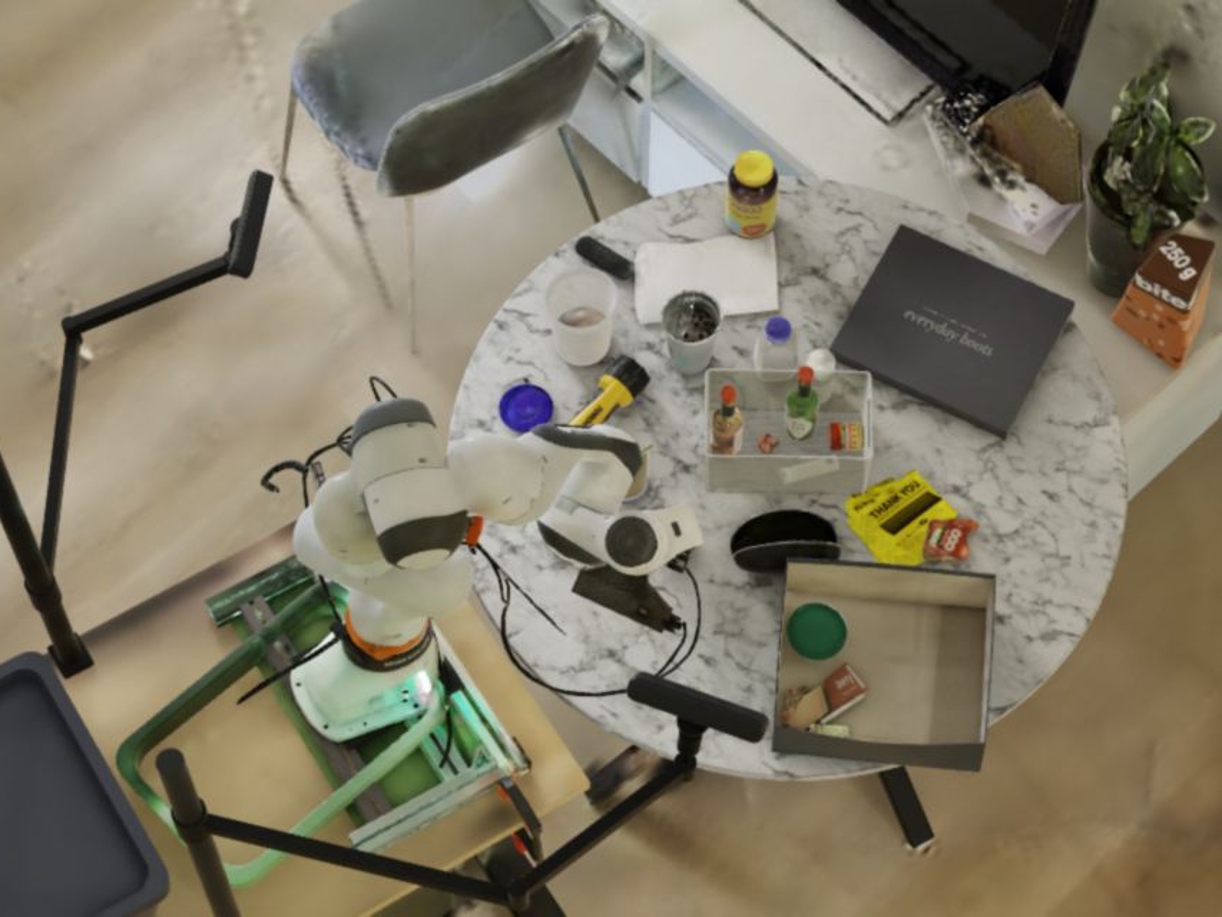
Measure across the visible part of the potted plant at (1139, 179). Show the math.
True size ~ 18.2 cm
Opposite edges: (1091, 158), (1198, 206)
Size in the image = sqrt((1198 - 1091)**2 + (206 - 158)**2) = 117 px
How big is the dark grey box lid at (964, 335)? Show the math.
True size ~ 30.8 cm
Opposite edges: (863, 289), (1041, 371)
Size in the image = sqrt((1041 - 863)**2 + (371 - 289)**2) = 196 px
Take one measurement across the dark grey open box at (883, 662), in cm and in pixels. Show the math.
True size ~ 31.6 cm
Opposite edges: (777, 654), (991, 672)
Size in the image = sqrt((991 - 777)**2 + (672 - 654)**2) = 215 px
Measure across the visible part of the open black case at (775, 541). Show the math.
True size ~ 16.8 cm
Opposite edges: (732, 554), (833, 526)
Size in the image = sqrt((833 - 732)**2 + (554 - 526)**2) = 105 px
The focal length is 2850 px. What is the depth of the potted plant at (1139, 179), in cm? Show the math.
Depth = focal length * true size / size in the image = 2850 * 18.2 / 117 = 443.3 cm
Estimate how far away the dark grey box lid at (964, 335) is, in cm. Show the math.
Depth = focal length * true size / size in the image = 2850 * 30.8 / 196 = 447.9 cm
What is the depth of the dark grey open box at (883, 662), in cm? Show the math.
Depth = focal length * true size / size in the image = 2850 * 31.6 / 215 = 418.9 cm
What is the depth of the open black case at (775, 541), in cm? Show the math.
Depth = focal length * true size / size in the image = 2850 * 16.8 / 105 = 456.0 cm
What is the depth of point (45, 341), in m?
5.44
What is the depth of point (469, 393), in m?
4.51
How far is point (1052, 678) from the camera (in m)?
5.03
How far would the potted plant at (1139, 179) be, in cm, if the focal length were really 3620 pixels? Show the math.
Depth = focal length * true size / size in the image = 3620 * 18.2 / 117 = 563.1 cm
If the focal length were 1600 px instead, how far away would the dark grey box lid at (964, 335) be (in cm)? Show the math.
Depth = focal length * true size / size in the image = 1600 * 30.8 / 196 = 251.4 cm
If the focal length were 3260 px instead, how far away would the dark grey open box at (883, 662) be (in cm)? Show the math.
Depth = focal length * true size / size in the image = 3260 * 31.6 / 215 = 479.1 cm
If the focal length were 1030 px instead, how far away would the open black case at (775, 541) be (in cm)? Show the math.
Depth = focal length * true size / size in the image = 1030 * 16.8 / 105 = 164.8 cm
